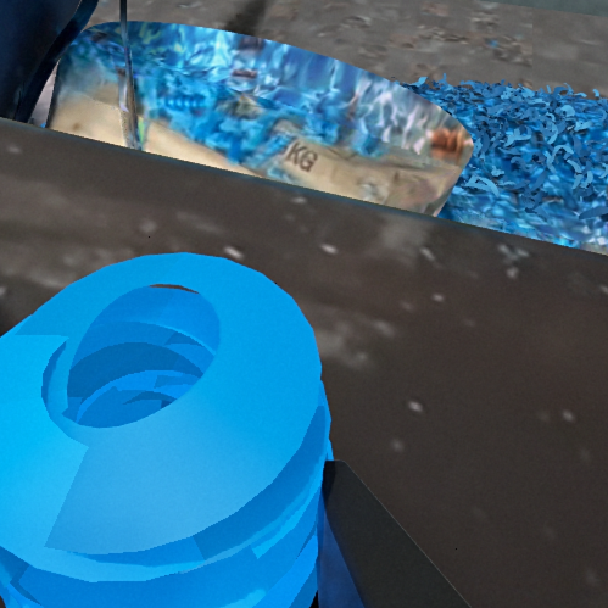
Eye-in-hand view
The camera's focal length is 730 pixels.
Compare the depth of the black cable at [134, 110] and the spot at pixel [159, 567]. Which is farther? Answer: Out of the black cable at [134, 110] and the spot at pixel [159, 567], the one further from the camera is the black cable at [134, 110].
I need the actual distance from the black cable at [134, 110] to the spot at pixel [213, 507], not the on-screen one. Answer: The 3D distance between the black cable at [134, 110] and the spot at pixel [213, 507] comes to 79.2 cm.
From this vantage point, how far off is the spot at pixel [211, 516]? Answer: The spot at pixel [211, 516] sits 7.6 cm from the camera.
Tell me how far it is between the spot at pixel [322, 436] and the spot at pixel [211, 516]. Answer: Taking depth into account, the spot at pixel [322, 436] and the spot at pixel [211, 516] are 2.0 cm apart.
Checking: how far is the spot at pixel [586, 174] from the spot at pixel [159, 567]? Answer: The actual distance between the spot at pixel [586, 174] and the spot at pixel [159, 567] is close to 104.2 cm.
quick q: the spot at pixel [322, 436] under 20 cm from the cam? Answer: Yes.
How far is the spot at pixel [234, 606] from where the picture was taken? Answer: Relative to the camera, the spot at pixel [234, 606] sits at a depth of 8.4 cm.
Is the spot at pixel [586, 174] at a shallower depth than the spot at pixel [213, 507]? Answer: No.
